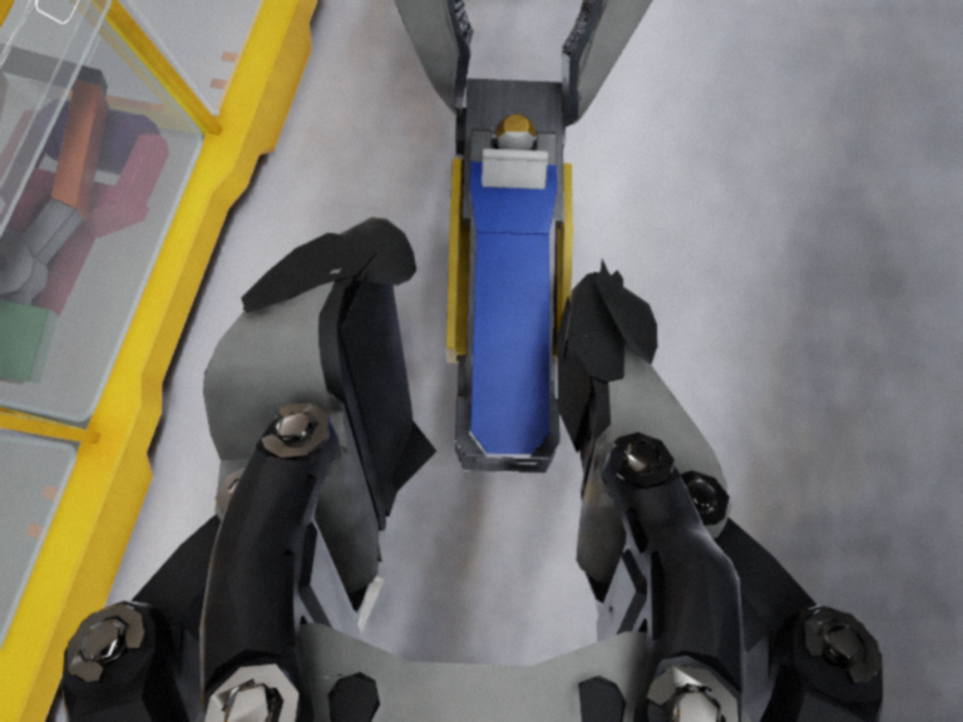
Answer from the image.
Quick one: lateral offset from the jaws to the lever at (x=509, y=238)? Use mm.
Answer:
right: 5
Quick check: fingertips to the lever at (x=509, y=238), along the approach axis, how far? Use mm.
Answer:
24
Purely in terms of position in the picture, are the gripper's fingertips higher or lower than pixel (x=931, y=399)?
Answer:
Higher
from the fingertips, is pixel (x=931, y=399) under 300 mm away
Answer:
Yes
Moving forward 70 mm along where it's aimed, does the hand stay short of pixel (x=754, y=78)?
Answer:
Yes
